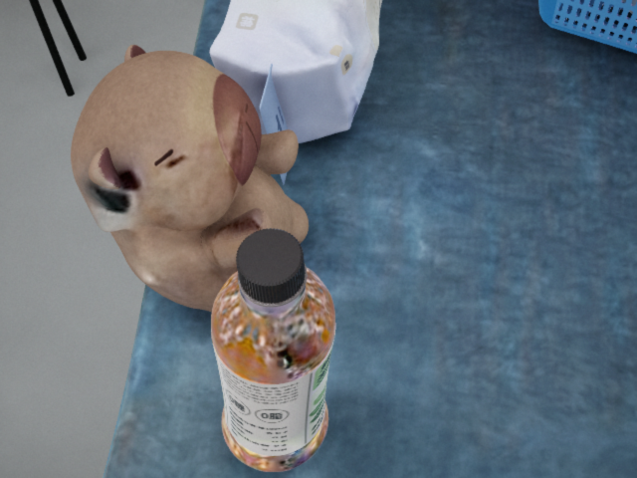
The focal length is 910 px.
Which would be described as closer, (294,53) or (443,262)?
(294,53)

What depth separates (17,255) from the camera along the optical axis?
153.1 centimetres

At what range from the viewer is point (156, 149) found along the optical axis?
495 mm

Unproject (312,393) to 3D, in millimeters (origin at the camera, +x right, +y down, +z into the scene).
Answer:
(-3, 82, 485)

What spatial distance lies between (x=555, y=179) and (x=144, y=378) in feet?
1.091

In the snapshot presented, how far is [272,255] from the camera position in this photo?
409 millimetres

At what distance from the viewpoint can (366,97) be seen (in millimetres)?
731

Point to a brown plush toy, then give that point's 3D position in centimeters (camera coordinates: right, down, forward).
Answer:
[200, 191], at (-6.6, -2.7, 51.3)

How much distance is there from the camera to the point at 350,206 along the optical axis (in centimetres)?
67.7

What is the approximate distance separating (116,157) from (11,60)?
1.380 metres

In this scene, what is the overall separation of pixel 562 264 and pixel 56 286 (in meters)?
1.045

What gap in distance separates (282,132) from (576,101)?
27.6cm

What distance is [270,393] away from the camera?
1.518 ft

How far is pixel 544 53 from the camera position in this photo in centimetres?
75.0

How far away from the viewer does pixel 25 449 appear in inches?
53.37

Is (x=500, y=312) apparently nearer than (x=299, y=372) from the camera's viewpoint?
No

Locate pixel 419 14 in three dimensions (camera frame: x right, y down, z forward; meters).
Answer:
(0.086, -0.191, 0.776)

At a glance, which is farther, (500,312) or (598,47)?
(598,47)

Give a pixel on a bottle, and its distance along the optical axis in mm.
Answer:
(279, 337), 432 mm
